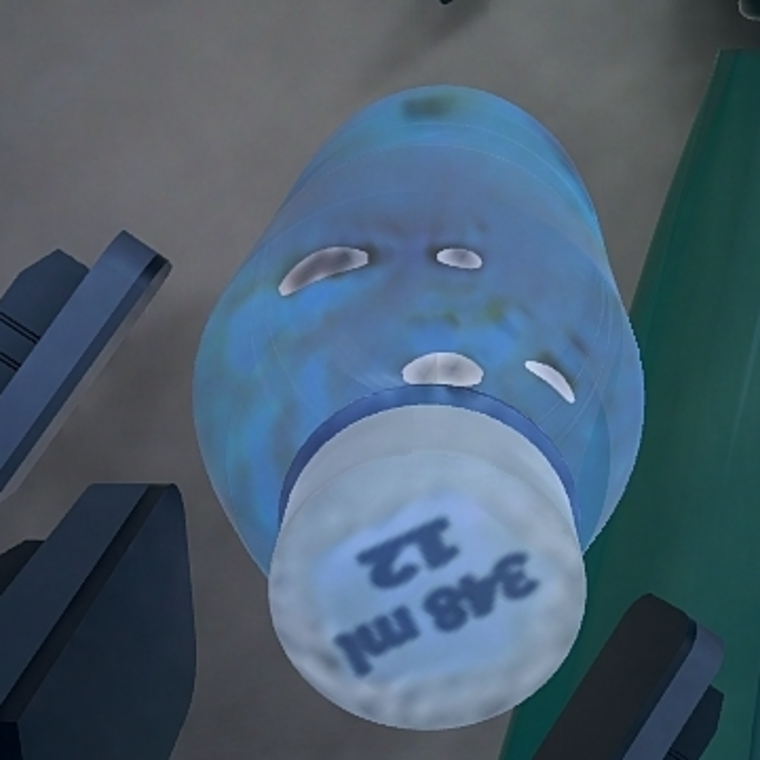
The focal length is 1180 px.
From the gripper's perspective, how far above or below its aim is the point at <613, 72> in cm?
3.4 centimeters up
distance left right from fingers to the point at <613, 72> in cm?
1.8 centimeters to the right
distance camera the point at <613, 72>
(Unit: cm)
22.4 centimeters
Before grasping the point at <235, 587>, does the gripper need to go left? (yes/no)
yes
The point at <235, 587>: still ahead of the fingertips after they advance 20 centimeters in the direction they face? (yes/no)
no
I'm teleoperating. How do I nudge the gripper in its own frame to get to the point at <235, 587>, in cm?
6.0 centimeters to the left, 7.4 centimeters down, 13.4 centimeters forward
